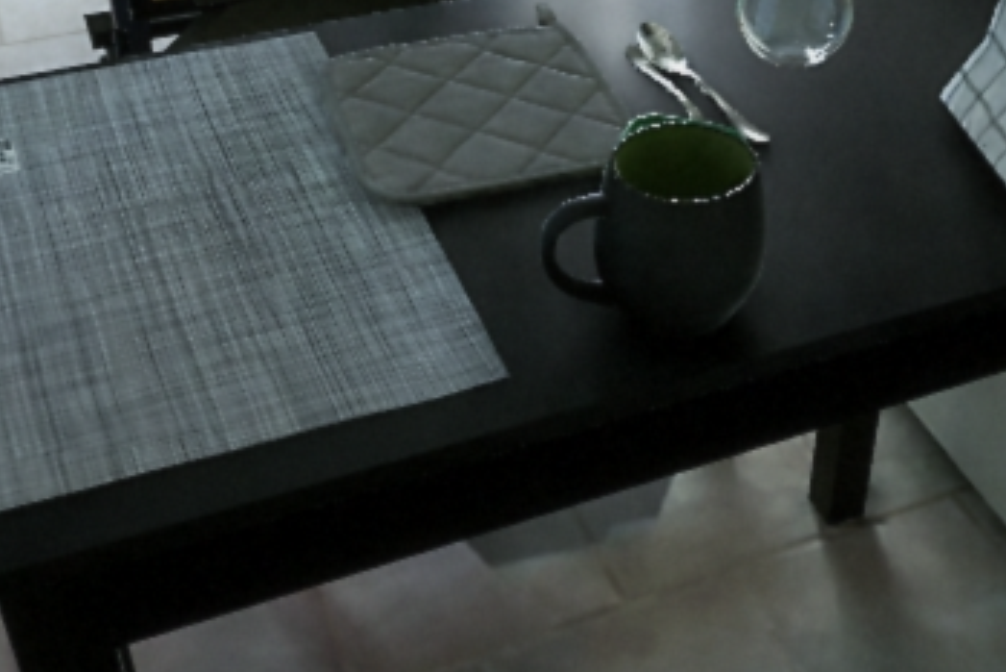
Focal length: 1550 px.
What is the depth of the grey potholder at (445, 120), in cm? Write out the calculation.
Real span ≈ 21.1 cm
Edges: (343, 147), (607, 78)
Span in pixels = √((607 - 343)² + (147 - 78)²) = 273 px
Depth = focal length × real span / span in pixels = 1550 × 21.1 / 273 = 119.8 cm
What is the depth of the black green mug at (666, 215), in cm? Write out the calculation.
Real span ≈ 12.6 cm
Edges: (623, 313), (707, 124)
Span in pixels = √((707 - 623)² + (313 - 124)²) = 207 px
Depth = focal length × real span / span in pixels = 1550 × 12.6 / 207 = 94.3 cm
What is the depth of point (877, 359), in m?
1.014
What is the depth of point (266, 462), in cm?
85.1
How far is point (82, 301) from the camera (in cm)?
95.1
